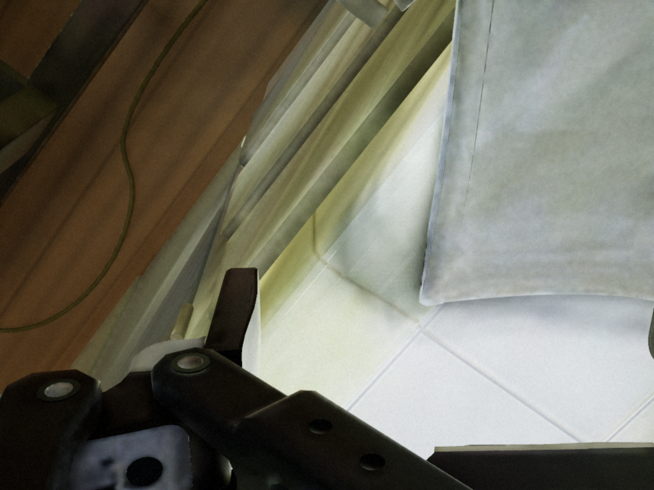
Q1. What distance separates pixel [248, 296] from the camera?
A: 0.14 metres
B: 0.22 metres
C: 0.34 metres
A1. A

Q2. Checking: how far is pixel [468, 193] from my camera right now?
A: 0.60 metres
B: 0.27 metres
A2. B

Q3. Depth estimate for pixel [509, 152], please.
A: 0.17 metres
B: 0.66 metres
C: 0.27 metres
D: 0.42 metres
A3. C

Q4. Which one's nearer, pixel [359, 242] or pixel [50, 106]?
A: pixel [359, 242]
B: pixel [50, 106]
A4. A

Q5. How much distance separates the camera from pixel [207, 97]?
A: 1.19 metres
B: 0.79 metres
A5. A

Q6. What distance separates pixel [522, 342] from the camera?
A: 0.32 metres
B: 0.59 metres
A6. A

